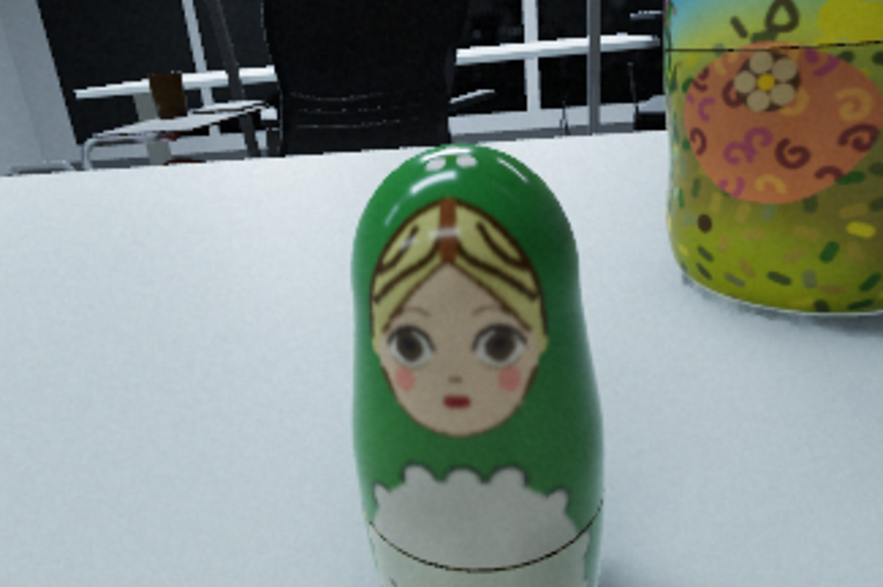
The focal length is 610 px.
The real-world width of the green doll @ (514,460) is close to 2.6 centimetres.
For the large pink doll @ (805,207) versus the office chair, the deeper object is the office chair.
From the look of it, the green doll @ (514,460) is 6.2 centimetres from the camera.
